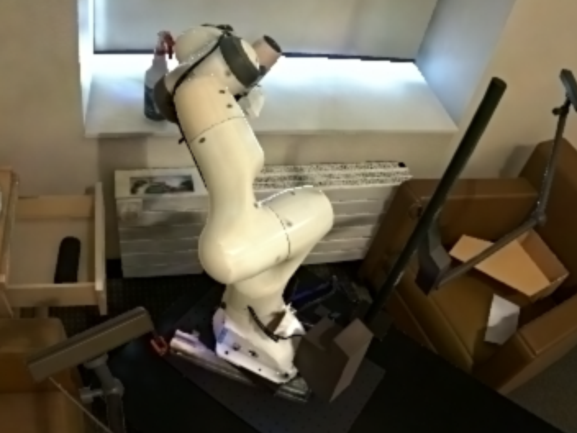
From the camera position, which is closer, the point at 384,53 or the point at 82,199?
the point at 82,199

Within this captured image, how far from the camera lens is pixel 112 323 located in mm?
637

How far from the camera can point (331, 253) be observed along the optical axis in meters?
2.08

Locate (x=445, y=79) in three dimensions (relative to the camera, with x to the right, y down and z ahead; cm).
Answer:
(60.4, -52.0, 192.7)

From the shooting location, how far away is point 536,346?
1392mm

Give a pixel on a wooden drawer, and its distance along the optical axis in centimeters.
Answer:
(2,269), 122.7 centimeters

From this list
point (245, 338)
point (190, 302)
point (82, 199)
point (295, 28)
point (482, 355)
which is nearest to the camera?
point (245, 338)

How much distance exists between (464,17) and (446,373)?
1.25m

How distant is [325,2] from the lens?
1.77 meters

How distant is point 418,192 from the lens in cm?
173.4

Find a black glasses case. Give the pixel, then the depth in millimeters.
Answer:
[61,274], 1379 millimeters

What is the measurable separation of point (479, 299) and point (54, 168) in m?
1.52

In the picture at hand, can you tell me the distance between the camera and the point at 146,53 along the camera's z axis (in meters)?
1.75

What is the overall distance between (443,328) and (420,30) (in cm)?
114.2

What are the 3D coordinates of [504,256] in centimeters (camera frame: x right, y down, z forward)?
(76.8, 15.4, 178.7)

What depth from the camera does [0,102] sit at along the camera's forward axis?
1349 millimetres

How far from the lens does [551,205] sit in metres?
1.81

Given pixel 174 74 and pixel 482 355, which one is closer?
pixel 174 74

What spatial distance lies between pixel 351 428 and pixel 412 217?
0.49m
